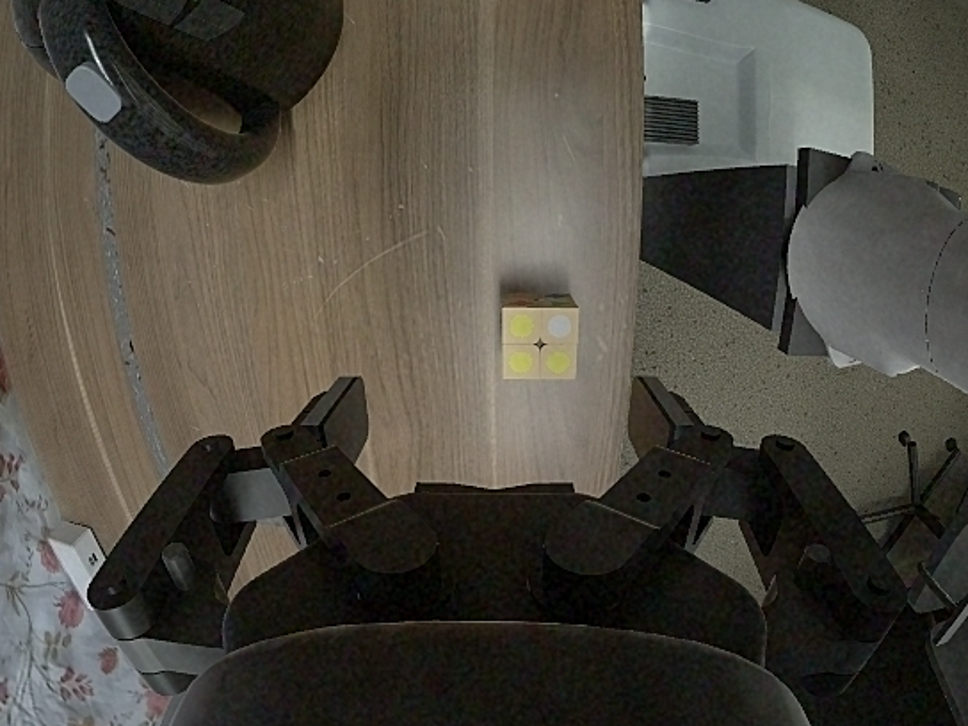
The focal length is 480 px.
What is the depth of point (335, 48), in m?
0.27
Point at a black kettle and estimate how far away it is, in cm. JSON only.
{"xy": [152, 20], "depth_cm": 12.3}
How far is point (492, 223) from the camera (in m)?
0.33
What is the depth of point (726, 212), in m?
0.42
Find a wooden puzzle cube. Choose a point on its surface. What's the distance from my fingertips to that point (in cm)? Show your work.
Where the fingertips would meet: pixel (497, 396), depth ≈ 15.6 cm
Wooden puzzle cube: pixel (541, 340), depth ≈ 30.8 cm
Forward = object depth − fingertip depth = 30.8 − 15.6 = 15.2 cm
Right of the fingertips ≈ 2.4 cm
Down from the fingertips ≈ -3.5 cm
Total distance = √(forward² + right² + down²) = √(15.2² + 2.4² + (-3.5)²) = 15.8 cm
